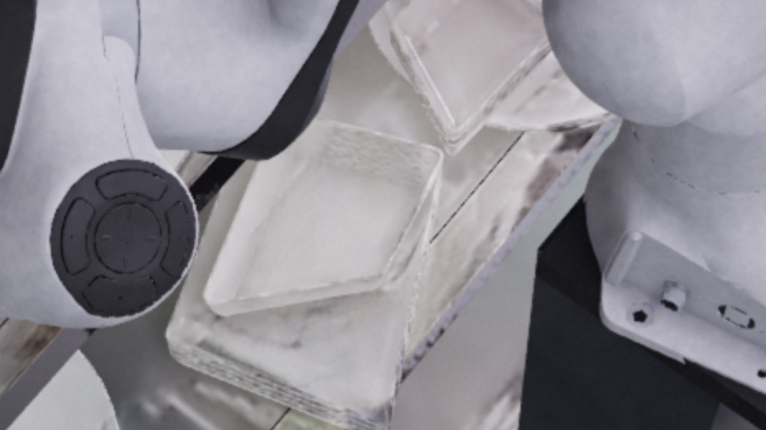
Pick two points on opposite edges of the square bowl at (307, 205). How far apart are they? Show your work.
True size ≈ 14.6 cm
Edges: (289, 304), (364, 128)
Size in the image = sqrt((364 - 289)^2 + (304 - 128)^2) = 191 px
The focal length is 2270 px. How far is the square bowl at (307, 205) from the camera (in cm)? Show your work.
Depth = focal length * true size / size in the image = 2270 * 14.6 / 191 = 173.5 cm
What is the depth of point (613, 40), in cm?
101.3
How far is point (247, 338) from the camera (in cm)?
172.1
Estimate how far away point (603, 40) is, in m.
1.016
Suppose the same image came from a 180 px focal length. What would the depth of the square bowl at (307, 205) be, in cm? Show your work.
Depth = focal length * true size / size in the image = 180 * 14.6 / 191 = 13.8 cm
